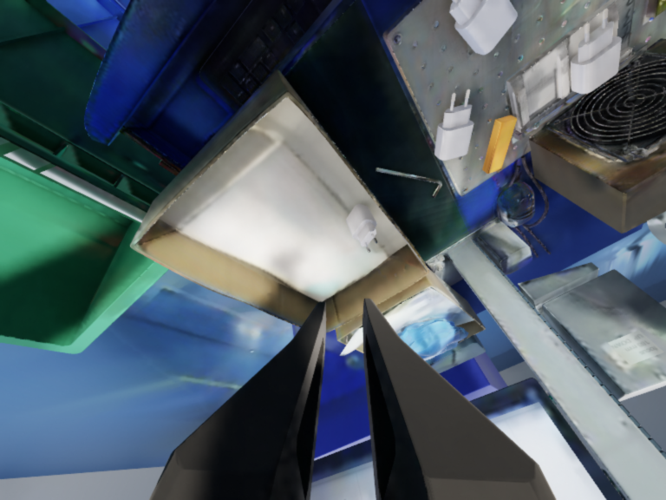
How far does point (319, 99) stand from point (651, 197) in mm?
410

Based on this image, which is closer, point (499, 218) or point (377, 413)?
point (377, 413)

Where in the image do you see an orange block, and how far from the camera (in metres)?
(503, 137), 0.369 metres

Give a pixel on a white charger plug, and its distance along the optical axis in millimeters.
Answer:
(448, 136), 334 millimeters

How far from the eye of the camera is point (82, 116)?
0.41m

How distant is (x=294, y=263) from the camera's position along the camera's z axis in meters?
0.46

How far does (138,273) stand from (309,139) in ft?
1.28

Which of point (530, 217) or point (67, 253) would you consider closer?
point (530, 217)

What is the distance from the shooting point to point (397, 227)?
381mm

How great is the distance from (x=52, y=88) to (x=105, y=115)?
201 millimetres

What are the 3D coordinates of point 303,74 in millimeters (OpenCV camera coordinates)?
(-31, -190, 284)

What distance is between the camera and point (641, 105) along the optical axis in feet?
1.03

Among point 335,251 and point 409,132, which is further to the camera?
point 335,251

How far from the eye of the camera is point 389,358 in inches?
2.68

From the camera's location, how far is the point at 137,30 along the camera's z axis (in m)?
0.27

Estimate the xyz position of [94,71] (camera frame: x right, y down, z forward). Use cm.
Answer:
(-45.7, -34.2, 50.3)

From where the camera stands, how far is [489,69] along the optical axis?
31.5cm

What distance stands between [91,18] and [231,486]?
0.97 metres

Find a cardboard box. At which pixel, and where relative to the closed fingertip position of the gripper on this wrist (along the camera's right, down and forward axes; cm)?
(192, 266), offset (-18.9, -0.5, 22.6)

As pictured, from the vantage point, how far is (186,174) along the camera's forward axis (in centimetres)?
28.5
